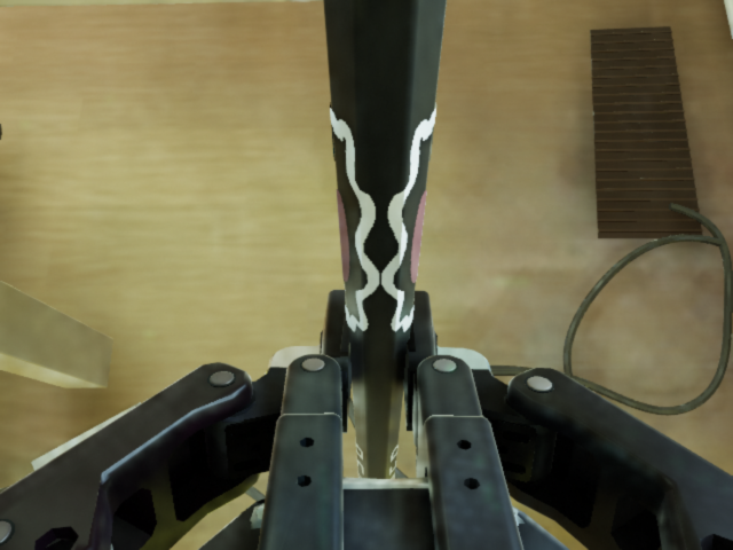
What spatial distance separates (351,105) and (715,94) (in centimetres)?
96.4

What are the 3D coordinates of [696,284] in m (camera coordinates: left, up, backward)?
(-0.421, -0.012, -0.791)

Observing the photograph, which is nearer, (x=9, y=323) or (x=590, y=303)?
(x=9, y=323)

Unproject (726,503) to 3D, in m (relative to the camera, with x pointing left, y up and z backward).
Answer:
(-0.056, -0.036, -0.097)

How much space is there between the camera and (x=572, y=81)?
0.887 metres

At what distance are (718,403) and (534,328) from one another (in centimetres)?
23.2

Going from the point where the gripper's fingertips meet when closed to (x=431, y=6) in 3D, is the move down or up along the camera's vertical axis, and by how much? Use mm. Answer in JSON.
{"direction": "up", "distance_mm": 44}

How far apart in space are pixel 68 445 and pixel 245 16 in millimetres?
647

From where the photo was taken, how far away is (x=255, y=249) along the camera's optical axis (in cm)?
81.9

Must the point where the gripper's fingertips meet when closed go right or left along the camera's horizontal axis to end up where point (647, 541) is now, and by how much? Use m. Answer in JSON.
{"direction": "right", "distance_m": 0.049}

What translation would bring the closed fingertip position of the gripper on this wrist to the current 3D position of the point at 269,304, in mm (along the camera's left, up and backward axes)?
(127, -24, -616)

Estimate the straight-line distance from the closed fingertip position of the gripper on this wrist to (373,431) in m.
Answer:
0.036

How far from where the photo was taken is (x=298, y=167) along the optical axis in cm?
85.5

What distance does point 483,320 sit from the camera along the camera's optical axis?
78.3cm

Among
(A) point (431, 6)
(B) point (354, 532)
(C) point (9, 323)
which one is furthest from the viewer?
(C) point (9, 323)

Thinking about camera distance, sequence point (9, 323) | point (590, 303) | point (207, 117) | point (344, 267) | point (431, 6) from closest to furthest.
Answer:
point (431, 6) < point (344, 267) < point (9, 323) < point (590, 303) < point (207, 117)

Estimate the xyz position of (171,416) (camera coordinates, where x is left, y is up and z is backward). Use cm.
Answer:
(3.7, -2.6, -11.6)

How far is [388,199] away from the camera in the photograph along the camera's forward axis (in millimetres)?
96

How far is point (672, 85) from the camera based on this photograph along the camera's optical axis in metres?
0.878

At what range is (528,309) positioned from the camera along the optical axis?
0.786m

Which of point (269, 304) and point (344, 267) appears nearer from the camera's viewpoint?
point (344, 267)

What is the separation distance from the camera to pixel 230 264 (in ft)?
2.669

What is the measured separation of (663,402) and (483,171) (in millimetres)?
369

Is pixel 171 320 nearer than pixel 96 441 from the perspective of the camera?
No

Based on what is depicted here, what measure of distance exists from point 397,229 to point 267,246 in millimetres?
731

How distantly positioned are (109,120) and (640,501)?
918 millimetres

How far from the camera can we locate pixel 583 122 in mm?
867
